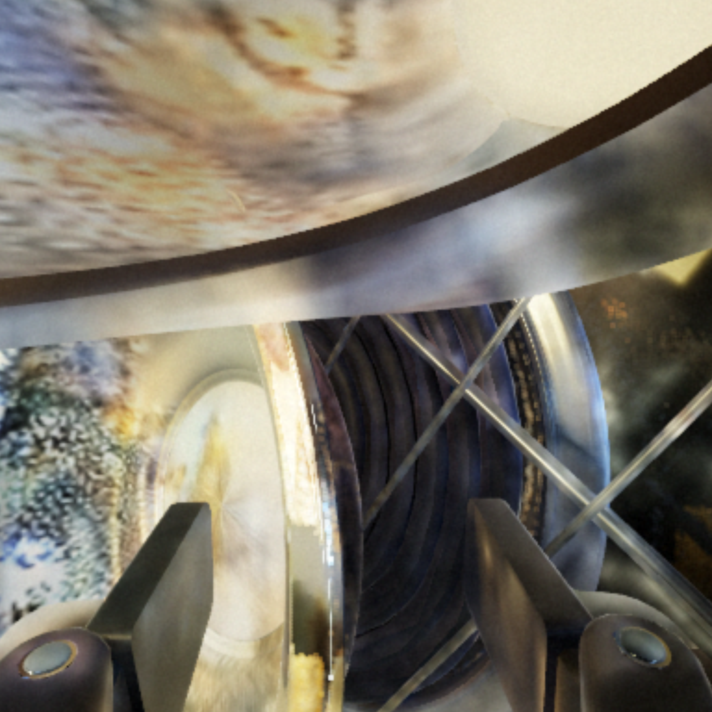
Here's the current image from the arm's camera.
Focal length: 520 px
Work out how far the spot at (553,507) is from the spot at (564,603).
[1] 16 cm
[2] 8 cm
[3] 32 cm
[4] 4 cm
[2] 8 cm
Give me the depth of the spot at (564,603).
[1] 11 cm
[2] 24 cm
[3] 16 cm
[4] 7 cm
[4] 7 cm
Report the depth value at the spot at (553,507).
[1] 44 cm
[2] 25 cm
[3] 8 cm
[4] 15 cm
[4] 15 cm
